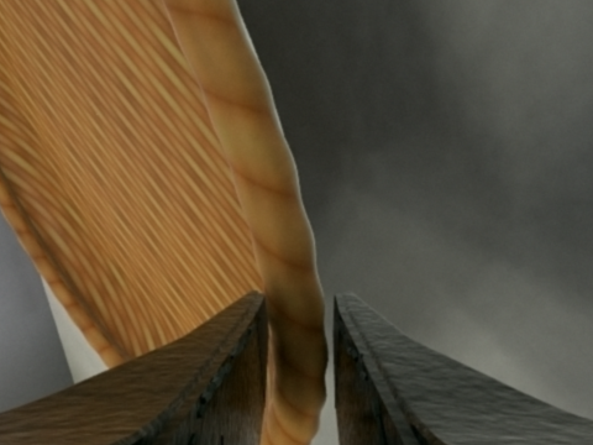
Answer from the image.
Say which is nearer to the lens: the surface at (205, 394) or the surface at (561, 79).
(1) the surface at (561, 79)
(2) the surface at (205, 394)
(2) the surface at (205, 394)
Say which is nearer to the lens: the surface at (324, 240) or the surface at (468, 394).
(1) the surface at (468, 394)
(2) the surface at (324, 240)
(1) the surface at (468, 394)
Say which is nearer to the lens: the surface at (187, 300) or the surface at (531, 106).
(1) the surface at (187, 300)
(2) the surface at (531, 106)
(2) the surface at (531, 106)
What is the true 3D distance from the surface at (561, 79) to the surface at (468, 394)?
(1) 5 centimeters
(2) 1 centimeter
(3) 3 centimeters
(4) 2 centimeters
(1) 5 centimeters
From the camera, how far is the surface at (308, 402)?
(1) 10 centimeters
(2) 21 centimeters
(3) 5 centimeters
(1) 10 centimeters
